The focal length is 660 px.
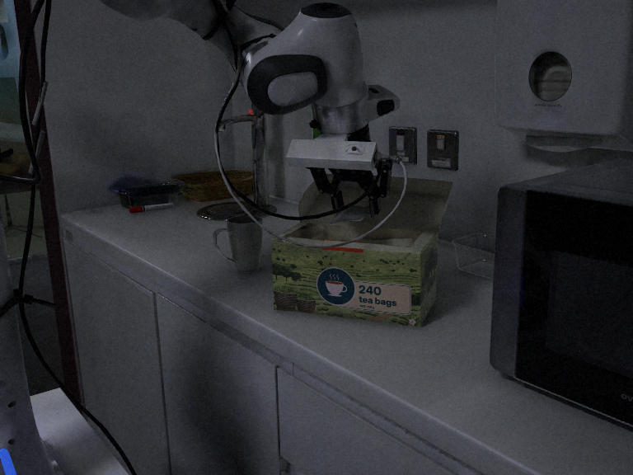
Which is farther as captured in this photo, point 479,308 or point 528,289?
point 479,308

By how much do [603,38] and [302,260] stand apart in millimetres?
569

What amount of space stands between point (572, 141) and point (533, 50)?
16.6cm

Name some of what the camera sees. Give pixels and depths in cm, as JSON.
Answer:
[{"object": "mug", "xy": [246, 253], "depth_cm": 128.9}]

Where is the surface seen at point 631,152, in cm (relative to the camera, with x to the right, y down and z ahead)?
(53.3, -14.3, 111.3)

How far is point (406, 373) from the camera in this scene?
87.6 cm

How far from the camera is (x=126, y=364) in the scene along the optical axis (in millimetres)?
1617

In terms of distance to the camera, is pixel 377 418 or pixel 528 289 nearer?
pixel 528 289

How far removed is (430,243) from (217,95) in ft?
4.020

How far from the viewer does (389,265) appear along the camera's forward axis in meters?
1.013

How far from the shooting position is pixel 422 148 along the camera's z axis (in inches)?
58.74

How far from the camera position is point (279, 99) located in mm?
905

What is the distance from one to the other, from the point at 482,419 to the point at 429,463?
0.288 feet

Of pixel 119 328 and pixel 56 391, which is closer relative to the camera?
pixel 56 391

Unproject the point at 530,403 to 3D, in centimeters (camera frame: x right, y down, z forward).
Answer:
(25.8, 20.0, 79.5)

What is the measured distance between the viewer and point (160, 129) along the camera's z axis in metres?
1.983

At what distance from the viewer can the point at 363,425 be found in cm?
88.6

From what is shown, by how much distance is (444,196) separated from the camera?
121.3 cm
